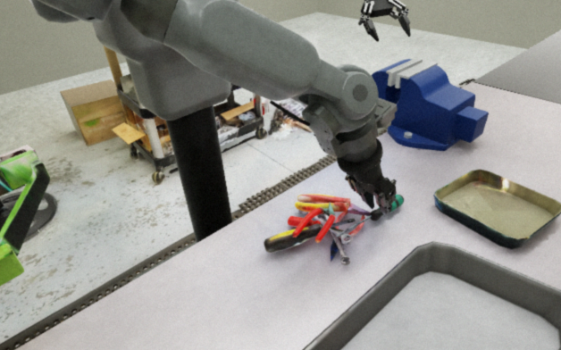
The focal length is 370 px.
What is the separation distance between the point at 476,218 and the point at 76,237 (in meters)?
2.021

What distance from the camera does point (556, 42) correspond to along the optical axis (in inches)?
65.10

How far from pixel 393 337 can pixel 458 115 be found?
2.021 ft

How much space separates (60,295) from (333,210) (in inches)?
61.98

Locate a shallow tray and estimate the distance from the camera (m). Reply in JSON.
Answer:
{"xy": [497, 206], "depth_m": 0.777}

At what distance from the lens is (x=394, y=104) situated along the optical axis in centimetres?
58.4

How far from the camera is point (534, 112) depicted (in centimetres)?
111.8

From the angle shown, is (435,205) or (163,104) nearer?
(435,205)

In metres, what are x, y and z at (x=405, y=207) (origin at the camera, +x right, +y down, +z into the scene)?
(0.267, 0.070, 0.794)

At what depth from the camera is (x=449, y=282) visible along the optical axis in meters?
0.628

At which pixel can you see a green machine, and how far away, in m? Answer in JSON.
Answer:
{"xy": [6, 252], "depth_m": 0.478}

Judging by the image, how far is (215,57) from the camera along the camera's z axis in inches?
16.92

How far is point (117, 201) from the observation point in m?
2.298

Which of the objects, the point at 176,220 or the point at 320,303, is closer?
the point at 320,303

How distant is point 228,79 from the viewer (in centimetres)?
49.6

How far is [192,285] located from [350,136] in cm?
37.5

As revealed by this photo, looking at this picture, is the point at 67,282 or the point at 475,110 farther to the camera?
the point at 67,282

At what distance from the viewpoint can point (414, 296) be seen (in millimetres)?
608

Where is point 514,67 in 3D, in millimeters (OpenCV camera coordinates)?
(902, -416, 1431)
